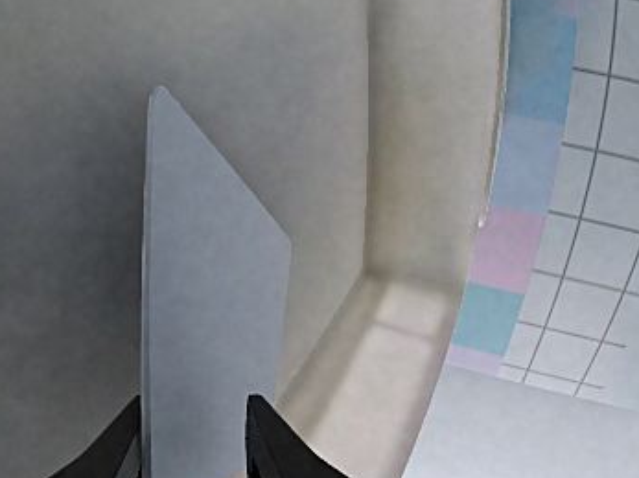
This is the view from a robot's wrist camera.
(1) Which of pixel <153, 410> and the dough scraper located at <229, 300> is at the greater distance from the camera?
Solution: the dough scraper located at <229, 300>
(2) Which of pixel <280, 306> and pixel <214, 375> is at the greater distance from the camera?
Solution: pixel <280, 306>
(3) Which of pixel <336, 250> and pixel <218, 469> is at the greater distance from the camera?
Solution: pixel <336, 250>
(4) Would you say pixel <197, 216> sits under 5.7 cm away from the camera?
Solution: nope
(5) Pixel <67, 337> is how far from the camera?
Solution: 10.2 cm
